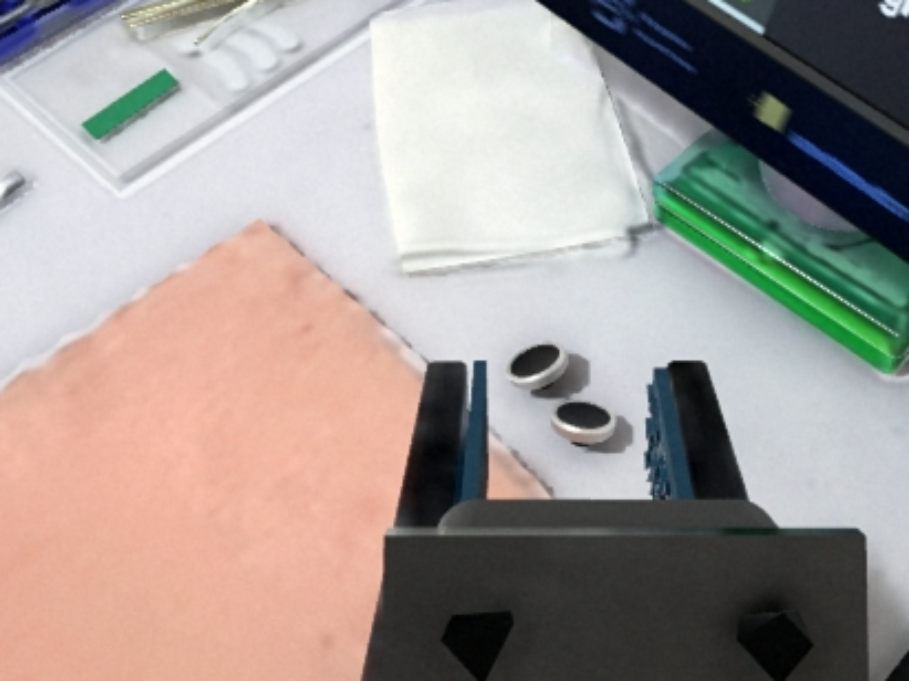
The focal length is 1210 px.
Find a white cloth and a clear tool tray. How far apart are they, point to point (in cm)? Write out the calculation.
White cloth: at (456, 91), depth: about 38.6 cm
Clear tool tray: at (111, 96), depth: about 38.8 cm
Difference in the image plane: about 11.1 cm
Depth difference = 38.8 - 38.6 = 0.2 cm
Total distance = sqrt(difference in the image plane^2 + depth difference^2) = sqrt(11.1^2 + 0.2^2) = 11.1 cm
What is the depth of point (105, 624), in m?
0.273
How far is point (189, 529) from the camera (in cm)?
28.7
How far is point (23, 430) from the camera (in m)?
0.305
